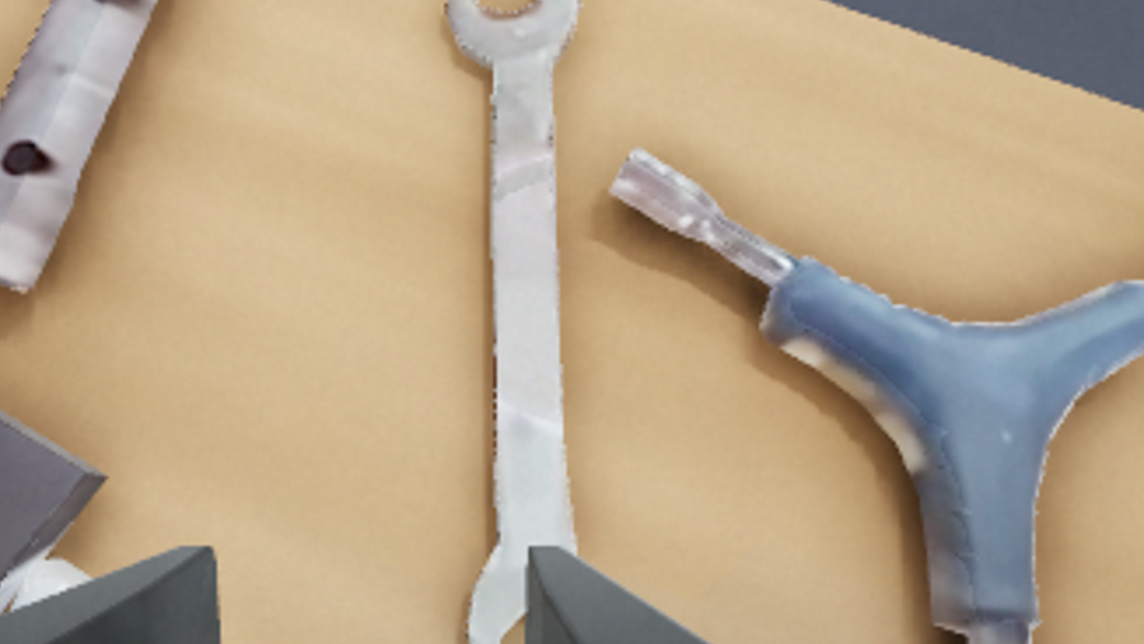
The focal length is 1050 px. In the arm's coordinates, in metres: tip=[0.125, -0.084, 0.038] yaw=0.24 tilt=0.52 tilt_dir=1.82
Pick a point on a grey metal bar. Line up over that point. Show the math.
Grey metal bar: at (89, 26)
Going straight down, the gripper lands at: (422, 580)
Offset right in the picture ≈ -0.055 m
Offset up in the picture ≈ 0.087 m
Picture right, in the arm's axes = (cos(yaw), sin(yaw)) = (cos(0.24), sin(0.24)) = (0.971, 0.238)
Picture up, in the arm's axes = (-sin(yaw), cos(yaw)) = (-0.238, 0.971)
Move = offset right × picture right + offset up × picture up = -0.055 × (0.971, 0.238) + 0.087 × (-0.238, 0.971) = (-0.074, 0.071) m
Goal = tip + move = (0.125, -0.084) + (-0.074, 0.071) = (0.051, -0.013) m
Length of the move = √((-0.074)² + 0.071²) = 0.103 m
Lined up to begin with (within 0.02 m)? 0.103 ≥ 0.02, so no
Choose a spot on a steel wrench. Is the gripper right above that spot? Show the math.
Steel wrench: at (523, 134)
Going straight down, the gripper lands at: (422, 580)
Offset right in the picture ≈ 0.017 m
Offset up in the picture ≈ 0.072 m
Picture right, in the arm's axes = (cos(yaw), sin(yaw)) = (cos(0.24), sin(0.24)) = (0.971, 0.238)
Picture up, in the arm's axes = (-sin(yaw), cos(yaw)) = (-0.238, 0.971)
Move = offset right × picture right + offset up × picture up = 0.017 × (0.971, 0.238) + 0.072 × (-0.238, 0.971) = (-0.001, 0.074) m
Goal = tip + move = (0.125, -0.084) + (-0.001, 0.074) = (0.124, -0.010) m
Length of the move = √((-0.001)² + 0.074²) = 0.074 m
Lined up (within 0.02 m)? 0.074 ≥ 0.02, so no
